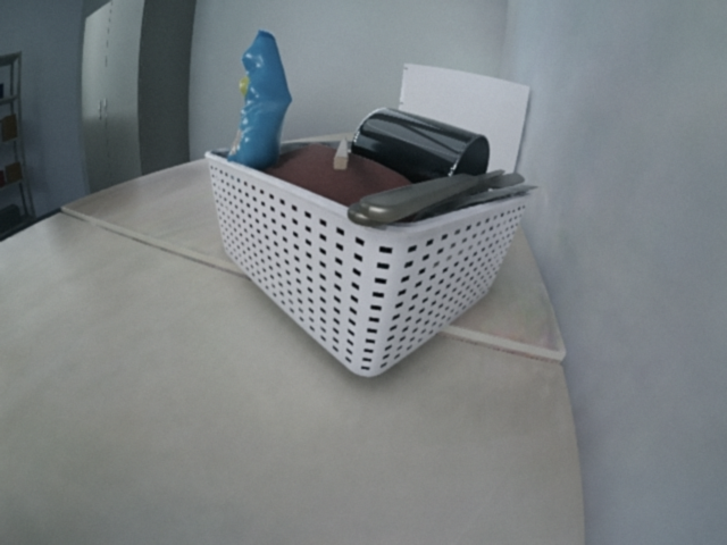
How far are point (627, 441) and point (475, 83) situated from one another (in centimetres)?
58.4

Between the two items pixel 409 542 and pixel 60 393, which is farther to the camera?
pixel 60 393

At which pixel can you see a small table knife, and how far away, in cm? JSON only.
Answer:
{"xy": [406, 199], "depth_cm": 9.7}

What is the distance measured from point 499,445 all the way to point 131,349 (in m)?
0.223

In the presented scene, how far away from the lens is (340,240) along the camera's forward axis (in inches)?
4.98

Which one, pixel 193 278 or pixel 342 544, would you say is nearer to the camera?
pixel 342 544

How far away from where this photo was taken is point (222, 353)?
0.563ft

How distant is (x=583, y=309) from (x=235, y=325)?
238 mm

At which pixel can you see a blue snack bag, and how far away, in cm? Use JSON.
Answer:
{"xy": [264, 120], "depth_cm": 17.3}

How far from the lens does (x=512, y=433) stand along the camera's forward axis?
0.460 feet

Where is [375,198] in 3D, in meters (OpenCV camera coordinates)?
(0.004, -0.023, 0.094)

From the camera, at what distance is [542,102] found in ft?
1.247

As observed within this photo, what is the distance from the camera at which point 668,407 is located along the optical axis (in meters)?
0.073

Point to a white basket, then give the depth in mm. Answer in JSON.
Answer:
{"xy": [390, 232], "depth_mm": 106}

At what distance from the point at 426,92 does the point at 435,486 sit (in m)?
0.599

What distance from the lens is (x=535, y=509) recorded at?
10.0 cm

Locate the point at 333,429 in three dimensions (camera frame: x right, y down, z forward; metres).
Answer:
(-0.015, 0.076, 0.138)

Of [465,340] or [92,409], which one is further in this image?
[465,340]

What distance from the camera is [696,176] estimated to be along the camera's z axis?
7.6cm

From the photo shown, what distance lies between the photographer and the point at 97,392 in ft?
0.407
